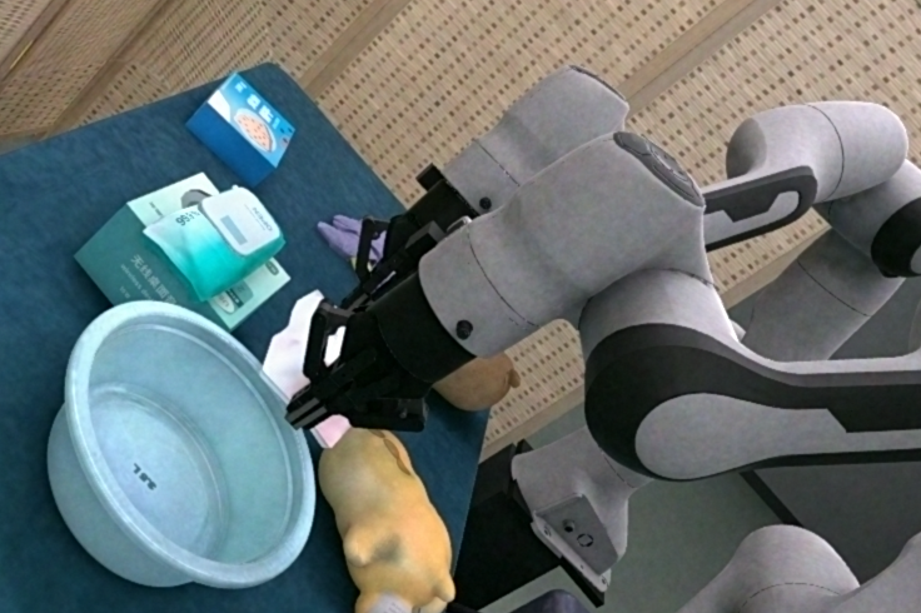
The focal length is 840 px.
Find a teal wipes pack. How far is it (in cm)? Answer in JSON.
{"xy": [190, 249], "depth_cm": 82.4}
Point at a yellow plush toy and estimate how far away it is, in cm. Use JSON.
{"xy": [408, 586], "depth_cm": 81.8}
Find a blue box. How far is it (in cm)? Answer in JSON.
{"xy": [239, 119], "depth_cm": 125.3}
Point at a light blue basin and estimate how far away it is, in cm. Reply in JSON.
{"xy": [135, 444], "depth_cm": 76.6}
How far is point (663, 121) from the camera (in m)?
1.88
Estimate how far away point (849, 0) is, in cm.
171.5
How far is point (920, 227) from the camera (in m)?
0.90
